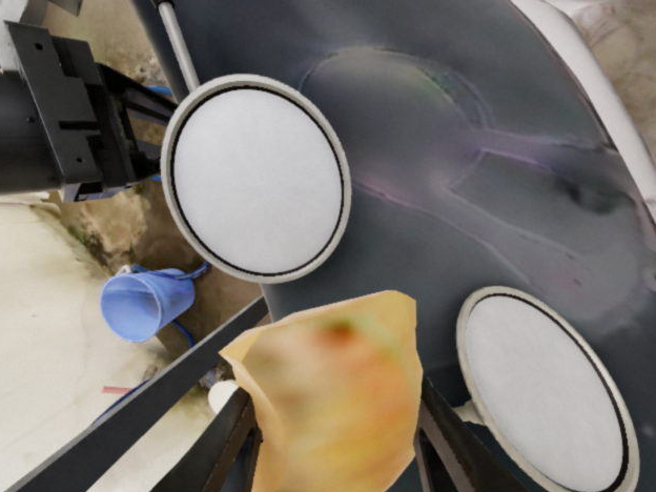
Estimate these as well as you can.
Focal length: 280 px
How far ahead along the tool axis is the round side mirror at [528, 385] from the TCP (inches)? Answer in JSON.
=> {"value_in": 1.6}
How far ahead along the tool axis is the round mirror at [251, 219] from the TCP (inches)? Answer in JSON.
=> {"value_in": 3.6}
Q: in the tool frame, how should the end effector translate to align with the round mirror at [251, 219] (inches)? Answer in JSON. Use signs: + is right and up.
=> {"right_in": -1.9, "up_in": 1.0}
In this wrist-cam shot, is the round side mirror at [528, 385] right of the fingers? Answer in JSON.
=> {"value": true}
